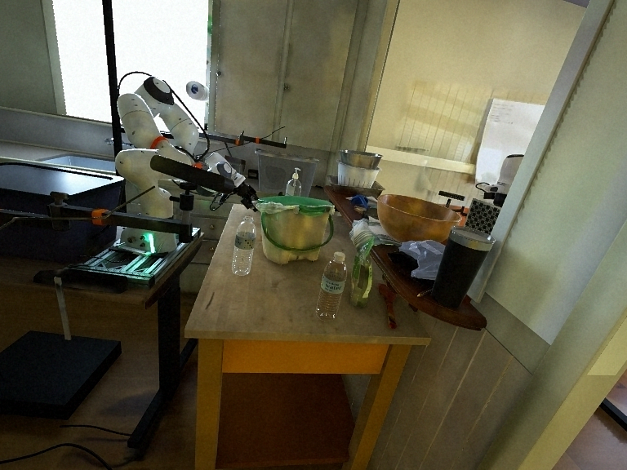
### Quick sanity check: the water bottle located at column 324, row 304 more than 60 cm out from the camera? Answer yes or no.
yes

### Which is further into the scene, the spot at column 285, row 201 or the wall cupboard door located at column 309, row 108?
wall cupboard door located at column 309, row 108

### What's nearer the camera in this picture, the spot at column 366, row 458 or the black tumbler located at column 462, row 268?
black tumbler located at column 462, row 268

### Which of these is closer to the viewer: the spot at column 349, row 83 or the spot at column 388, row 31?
spot at column 388, row 31

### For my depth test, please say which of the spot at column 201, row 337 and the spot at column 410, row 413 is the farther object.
spot at column 410, row 413

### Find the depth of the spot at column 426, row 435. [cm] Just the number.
81.8

